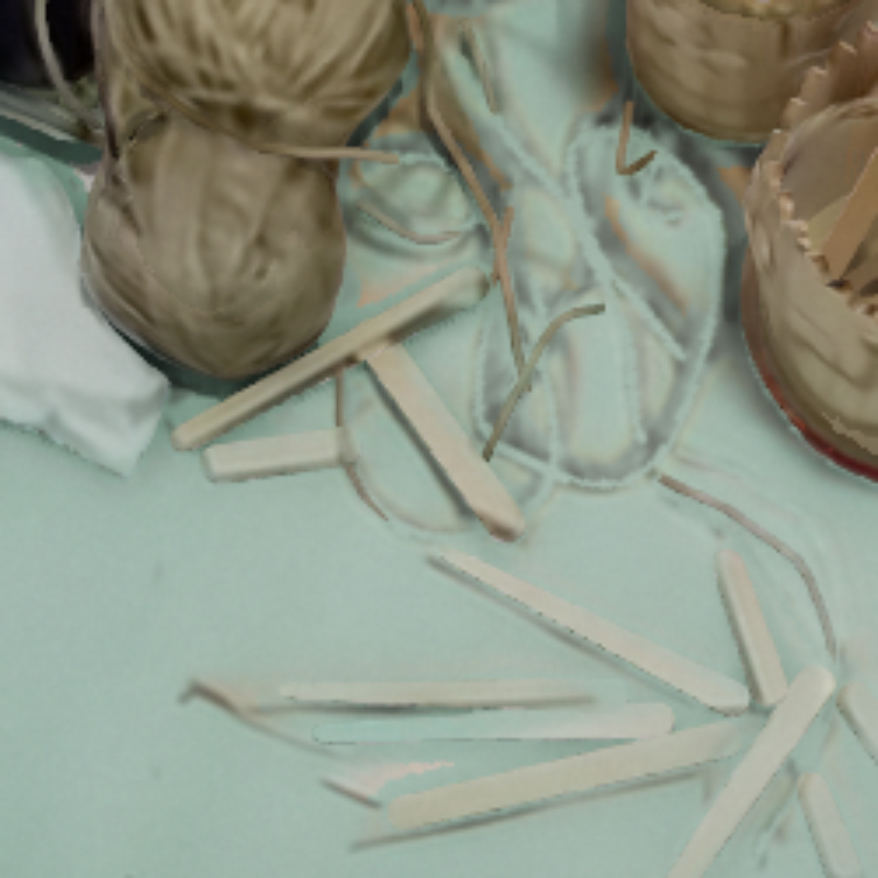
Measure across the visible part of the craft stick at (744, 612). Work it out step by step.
Real span ~ 4.4 cm
Endpoints: (723, 549), (775, 706)
Span in the image = sqrt((775 - 723)**2 + (706 - 549)**2) = 165 px
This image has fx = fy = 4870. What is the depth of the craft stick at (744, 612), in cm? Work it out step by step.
Depth = focal length * real span / span in the image = 4870 * 4.4 / 165 = 129.9 cm
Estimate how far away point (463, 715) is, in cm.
124.9
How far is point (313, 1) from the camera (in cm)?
124.0
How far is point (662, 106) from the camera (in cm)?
128.1
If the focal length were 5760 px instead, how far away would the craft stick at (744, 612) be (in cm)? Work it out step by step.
Depth = focal length * real span / span in the image = 5760 * 4.4 / 165 = 153.6 cm
